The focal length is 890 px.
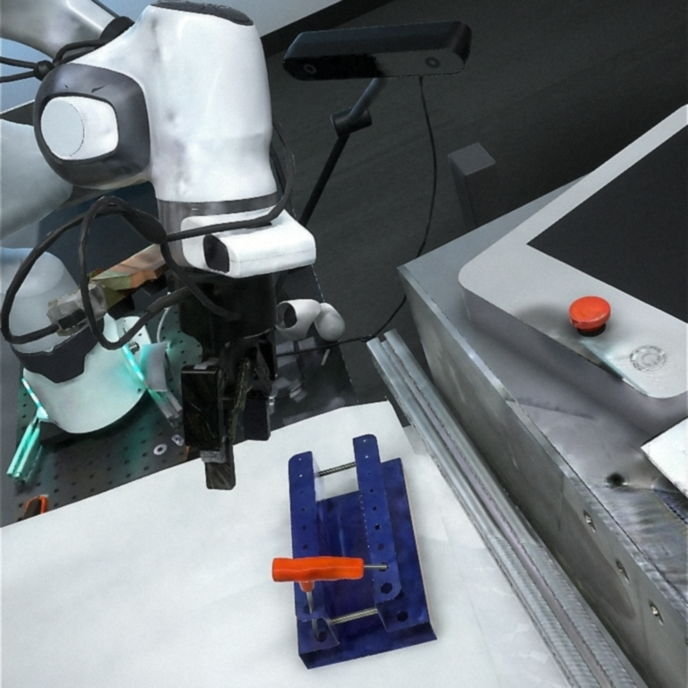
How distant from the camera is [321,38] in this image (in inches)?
30.17

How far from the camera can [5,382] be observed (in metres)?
1.425

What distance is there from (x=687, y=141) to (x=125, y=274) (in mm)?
517

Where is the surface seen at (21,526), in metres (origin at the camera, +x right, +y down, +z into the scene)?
(-0.368, 0.208, 1.019)

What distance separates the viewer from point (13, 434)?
1.323 m

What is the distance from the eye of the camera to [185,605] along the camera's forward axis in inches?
35.65

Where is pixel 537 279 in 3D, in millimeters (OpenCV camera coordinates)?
(160, -53, 737)

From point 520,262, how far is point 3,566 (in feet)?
2.191

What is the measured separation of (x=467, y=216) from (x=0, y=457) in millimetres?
836

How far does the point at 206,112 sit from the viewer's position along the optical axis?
1.949 feet

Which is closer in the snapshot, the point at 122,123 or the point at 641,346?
the point at 122,123

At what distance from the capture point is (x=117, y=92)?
604 mm

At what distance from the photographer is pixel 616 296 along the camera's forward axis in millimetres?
696

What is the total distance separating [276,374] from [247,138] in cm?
22.5

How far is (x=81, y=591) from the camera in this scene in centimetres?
95.8

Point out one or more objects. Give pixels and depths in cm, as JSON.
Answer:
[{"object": "orange hex key", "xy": [316, 566], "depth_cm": 70.9}, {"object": "white rounded cylinder", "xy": [302, 321], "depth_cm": 123.0}]

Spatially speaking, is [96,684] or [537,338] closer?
[537,338]

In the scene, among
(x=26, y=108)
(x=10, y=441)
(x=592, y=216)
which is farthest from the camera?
(x=26, y=108)
